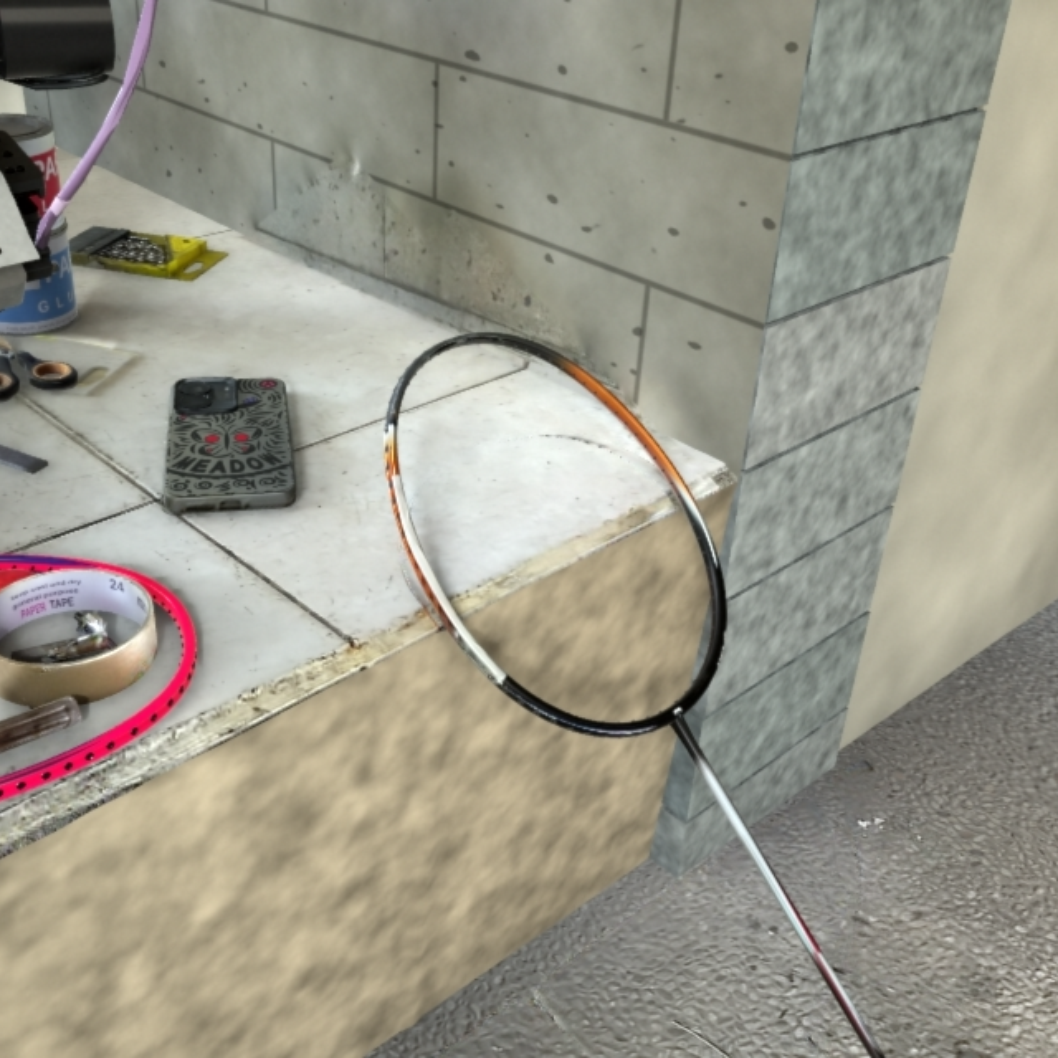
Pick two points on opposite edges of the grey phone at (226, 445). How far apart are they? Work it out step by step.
True size ≈ 7.6 cm
Edge pixels: (167, 445), (292, 445)
Size in pixels = 292 − 167 = 125 px
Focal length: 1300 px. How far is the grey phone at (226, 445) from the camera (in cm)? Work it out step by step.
Depth = focal length × true size / size in pixels = 1300 × 7.6 / 125 = 79.0 cm
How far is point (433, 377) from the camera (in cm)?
92.6
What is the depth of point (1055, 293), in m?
1.08
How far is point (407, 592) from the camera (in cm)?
68.9
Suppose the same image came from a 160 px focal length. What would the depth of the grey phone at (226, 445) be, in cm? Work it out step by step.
Depth = focal length × true size / size in pixels = 160 × 7.6 / 125 = 9.7 cm
